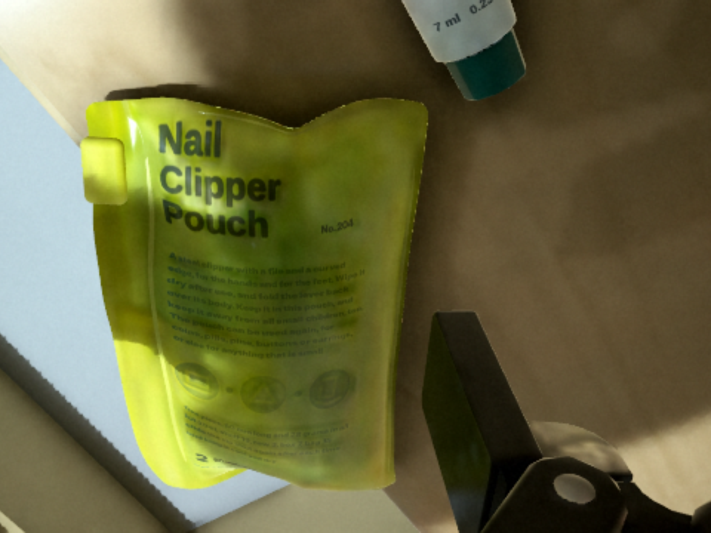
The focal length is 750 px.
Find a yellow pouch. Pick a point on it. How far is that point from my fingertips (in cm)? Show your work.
Where the fingertips would meet: at (190, 316), depth ≈ 14.7 cm
Yellow pouch: at (302, 394), depth ≈ 14.6 cm
Forward = object depth - fingertip depth = 14.6 - 14.7 = -0.1 cm
Right of the fingertips ≈ 2.2 cm
Down from the fingertips ≈ 1.5 cm
Distance = sqrt(forward^2 + right^2 + down^2) = sqrt((-0.1)^2 + 2.2^2 + 1.5^2) = 2.7 cm
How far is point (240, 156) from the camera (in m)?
0.131
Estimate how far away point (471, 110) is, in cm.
14.0
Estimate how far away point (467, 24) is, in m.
0.119
